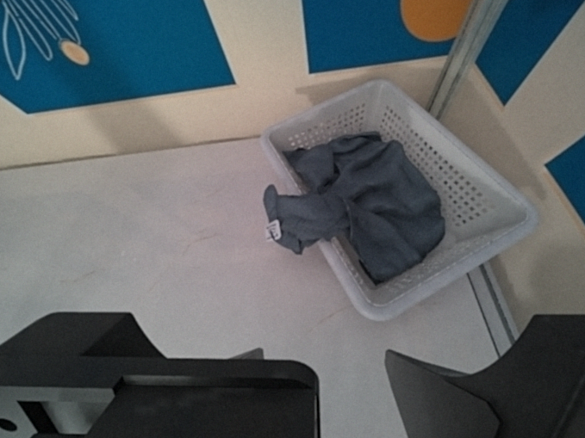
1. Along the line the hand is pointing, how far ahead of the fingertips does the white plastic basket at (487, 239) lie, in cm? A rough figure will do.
17 centimeters
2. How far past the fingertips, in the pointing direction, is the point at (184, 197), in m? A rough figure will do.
0.35 meters
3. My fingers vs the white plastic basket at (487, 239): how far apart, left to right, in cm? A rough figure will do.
right by 21 centimeters
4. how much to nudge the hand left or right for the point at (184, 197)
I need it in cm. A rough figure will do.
left by 27 centimeters
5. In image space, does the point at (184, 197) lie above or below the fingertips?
above
